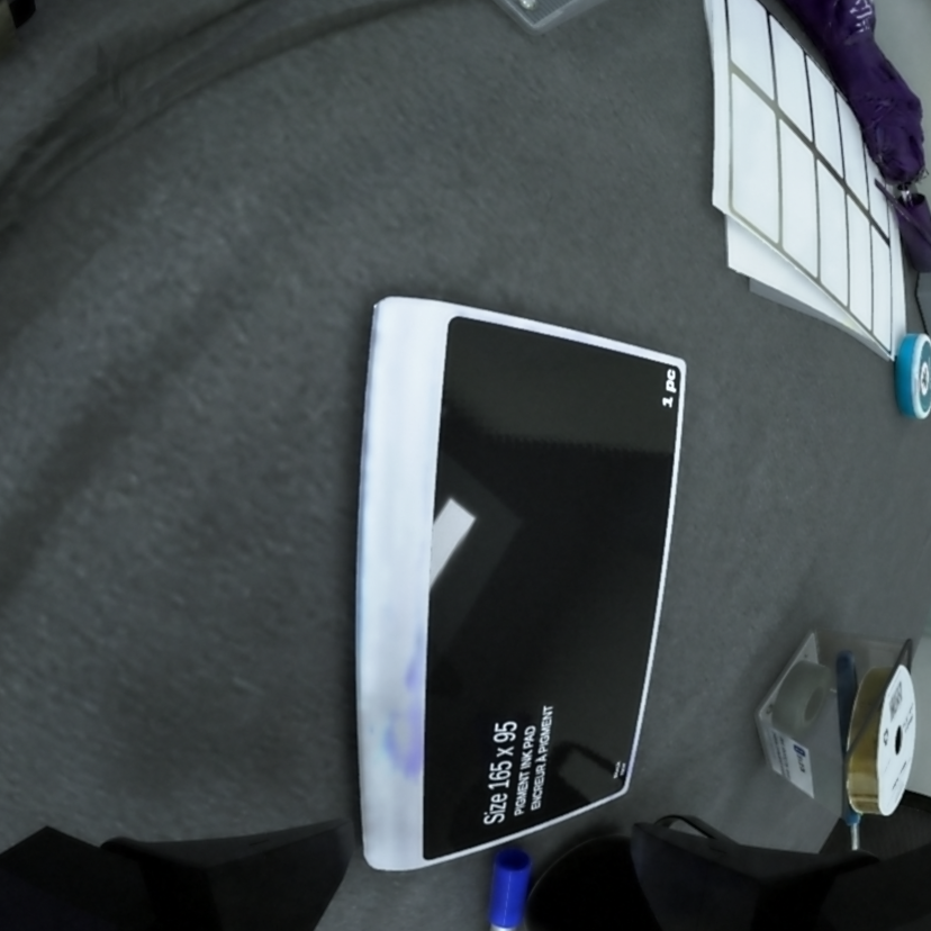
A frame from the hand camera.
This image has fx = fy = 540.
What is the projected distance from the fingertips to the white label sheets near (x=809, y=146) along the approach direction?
roughly 112 mm
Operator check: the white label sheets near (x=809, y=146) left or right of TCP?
right
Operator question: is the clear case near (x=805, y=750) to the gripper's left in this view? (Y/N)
N
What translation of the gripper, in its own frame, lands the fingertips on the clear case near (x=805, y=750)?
182 mm right, 44 mm down and 133 mm forward
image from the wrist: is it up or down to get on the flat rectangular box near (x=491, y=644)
up
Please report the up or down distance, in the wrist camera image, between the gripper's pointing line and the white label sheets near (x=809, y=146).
340 mm up
